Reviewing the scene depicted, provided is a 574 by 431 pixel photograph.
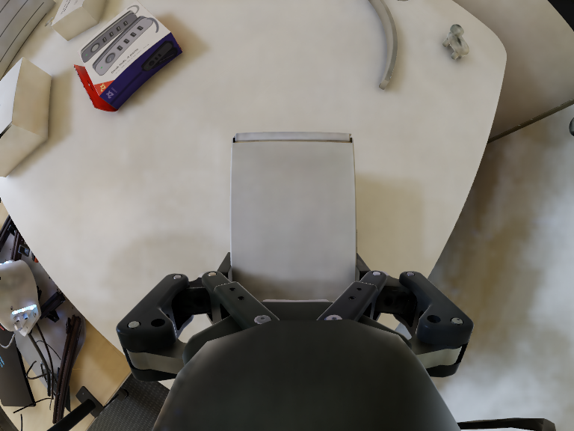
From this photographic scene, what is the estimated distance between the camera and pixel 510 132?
461 millimetres

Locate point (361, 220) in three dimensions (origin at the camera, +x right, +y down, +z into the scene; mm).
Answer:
(75, 5, 256)

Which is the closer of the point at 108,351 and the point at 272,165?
the point at 272,165

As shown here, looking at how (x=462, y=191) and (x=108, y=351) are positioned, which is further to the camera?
(x=108, y=351)

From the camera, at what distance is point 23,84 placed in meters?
0.204

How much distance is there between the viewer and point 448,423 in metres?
0.028

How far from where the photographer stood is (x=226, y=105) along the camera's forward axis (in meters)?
0.263

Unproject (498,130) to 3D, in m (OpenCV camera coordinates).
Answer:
(0.556, -0.223, 0.495)

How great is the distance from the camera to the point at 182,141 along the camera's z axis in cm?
26.2

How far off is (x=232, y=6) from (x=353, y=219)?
1.100ft

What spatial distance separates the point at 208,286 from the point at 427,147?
26.8 centimetres

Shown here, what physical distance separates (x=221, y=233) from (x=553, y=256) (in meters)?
0.453

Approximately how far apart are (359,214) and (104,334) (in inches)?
13.57

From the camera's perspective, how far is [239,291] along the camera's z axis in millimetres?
107

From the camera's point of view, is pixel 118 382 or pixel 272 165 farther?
pixel 118 382

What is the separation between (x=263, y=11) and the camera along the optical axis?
27.1 cm

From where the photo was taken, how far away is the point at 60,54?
27.5 centimetres
